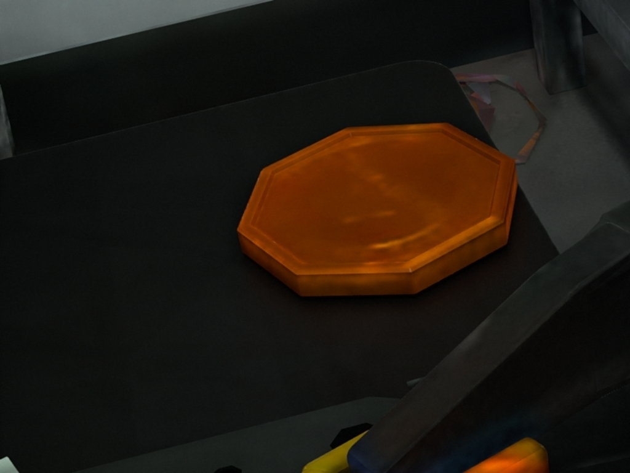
Subtracting the depth of point x=219, y=284 from that of point x=240, y=105 gives 7.3 cm.
Seen from the camera, the orange octagonal block at pixel x=346, y=191 lies at a depth of 39.9 cm.
A straight line from the orange octagonal block at pixel x=346, y=191 to point x=219, y=284 would be 3.8 cm long.
